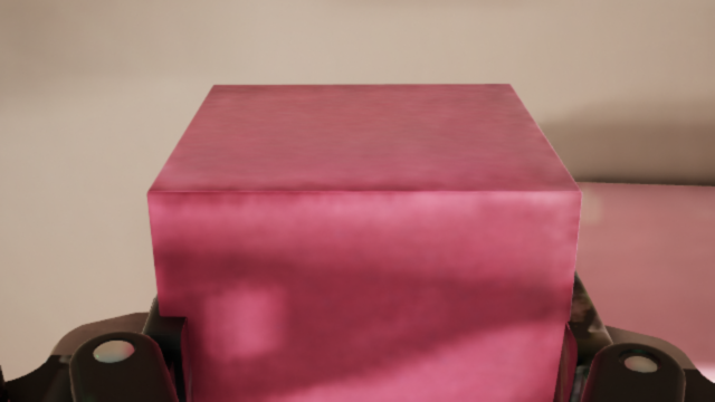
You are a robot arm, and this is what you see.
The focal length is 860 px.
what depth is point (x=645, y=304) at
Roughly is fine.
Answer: 26cm
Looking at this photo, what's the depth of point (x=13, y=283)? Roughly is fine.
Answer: 34cm
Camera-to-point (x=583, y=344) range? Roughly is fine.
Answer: 12cm
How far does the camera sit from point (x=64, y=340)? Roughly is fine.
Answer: 13cm
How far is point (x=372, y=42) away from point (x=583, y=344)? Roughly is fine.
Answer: 20cm
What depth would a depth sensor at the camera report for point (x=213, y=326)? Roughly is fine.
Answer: 13cm
